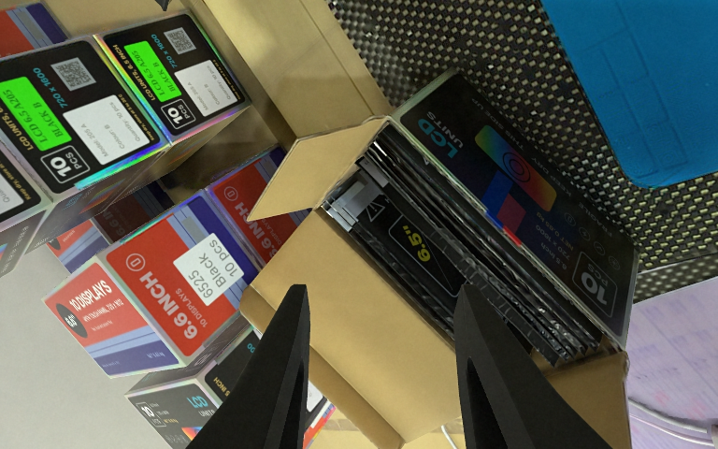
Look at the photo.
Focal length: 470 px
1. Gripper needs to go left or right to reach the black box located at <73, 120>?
Left.
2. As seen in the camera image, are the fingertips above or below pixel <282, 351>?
Above.
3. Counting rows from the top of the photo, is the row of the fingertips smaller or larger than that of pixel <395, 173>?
Larger.
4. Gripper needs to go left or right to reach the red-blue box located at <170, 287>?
Left.
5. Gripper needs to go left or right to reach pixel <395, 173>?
Right.
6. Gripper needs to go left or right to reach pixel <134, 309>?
Left.
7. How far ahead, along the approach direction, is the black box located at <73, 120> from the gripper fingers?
Around 8.3 inches.
